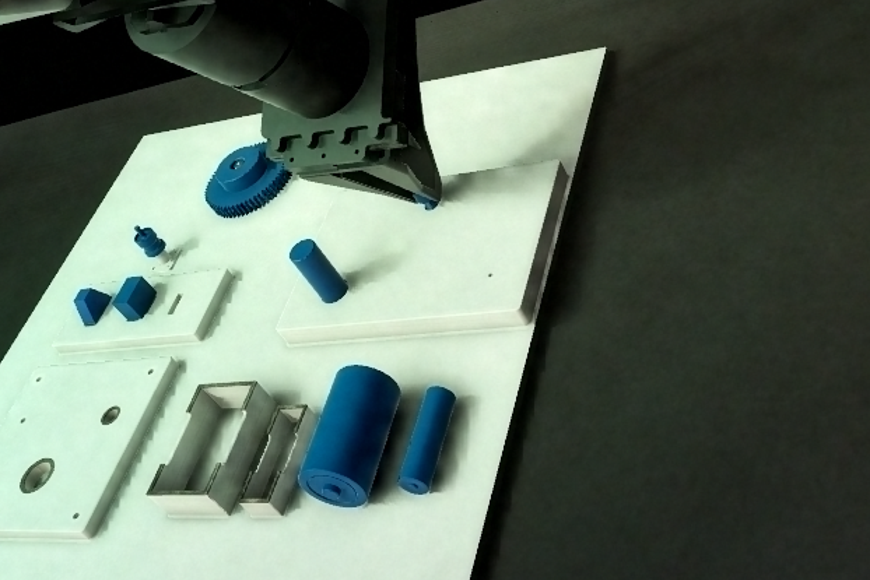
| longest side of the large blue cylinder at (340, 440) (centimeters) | 7 |
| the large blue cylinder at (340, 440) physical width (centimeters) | 3 |
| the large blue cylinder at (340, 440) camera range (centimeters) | 52 |
